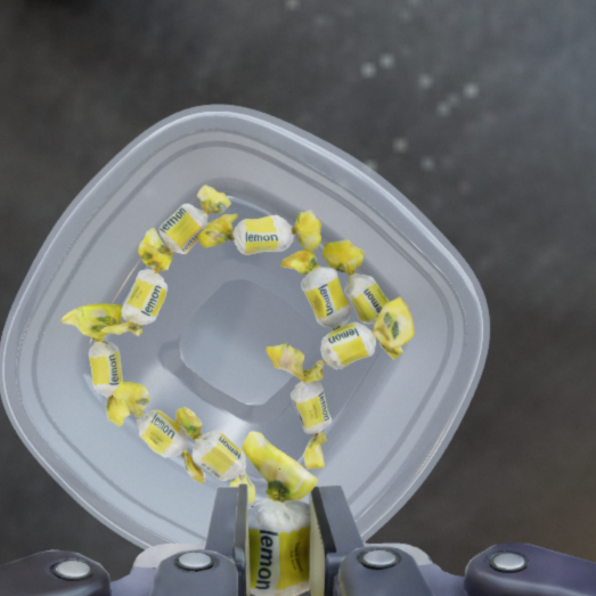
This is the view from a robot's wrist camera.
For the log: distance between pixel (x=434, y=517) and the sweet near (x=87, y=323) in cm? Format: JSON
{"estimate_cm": 19.4}

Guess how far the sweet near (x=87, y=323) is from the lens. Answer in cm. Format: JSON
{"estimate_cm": 23.9}

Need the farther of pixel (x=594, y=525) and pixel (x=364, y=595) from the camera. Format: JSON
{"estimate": "pixel (x=594, y=525)"}

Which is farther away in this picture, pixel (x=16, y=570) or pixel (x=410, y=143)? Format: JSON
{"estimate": "pixel (x=410, y=143)"}

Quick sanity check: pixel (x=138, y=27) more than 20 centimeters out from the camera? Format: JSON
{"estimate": true}

